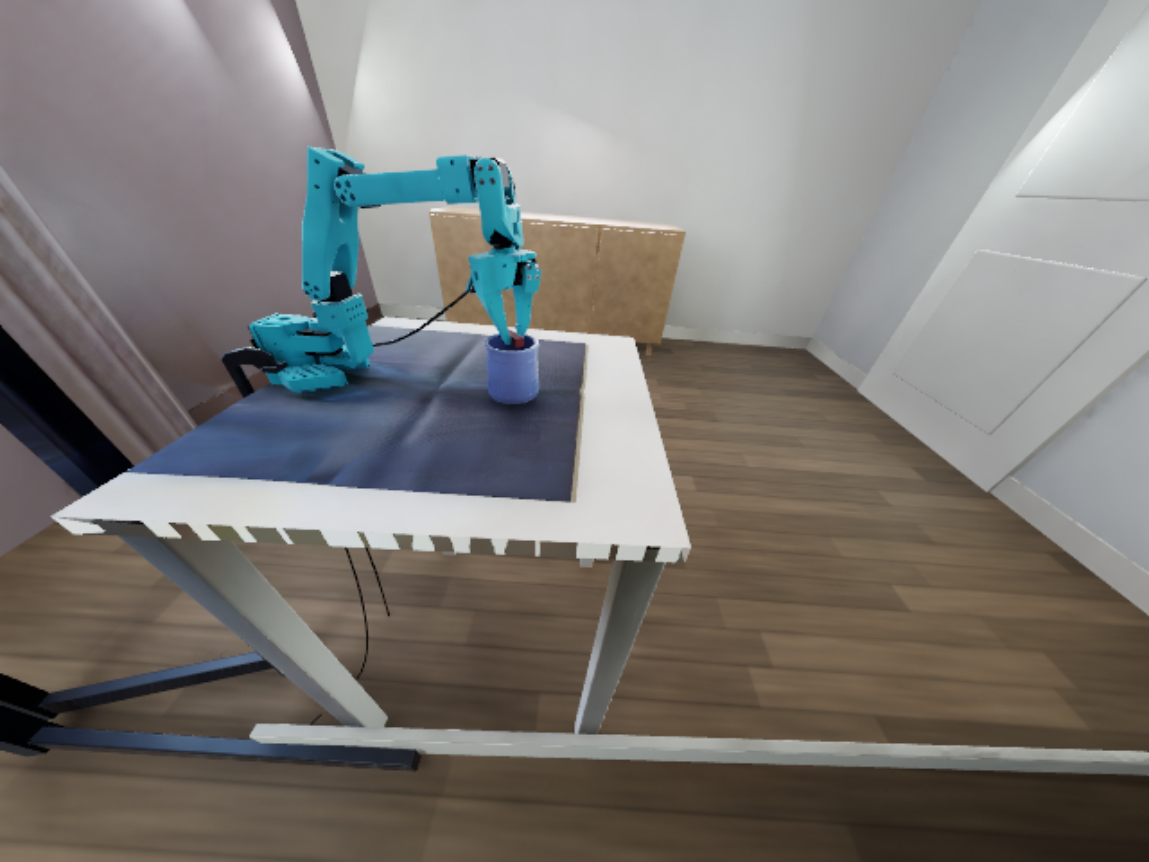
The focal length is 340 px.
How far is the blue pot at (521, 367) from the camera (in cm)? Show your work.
True size ~ 6.3 cm
Opposite edges: (486, 369), (538, 369)
Size in pixels = 538 - 486 = 52 px
Distance from the camera = focal length * true size / size in pixels = 340 * 6.3 / 52 = 41.2 cm
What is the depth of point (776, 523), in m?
1.266
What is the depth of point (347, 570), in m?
1.012
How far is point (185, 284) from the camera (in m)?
1.378
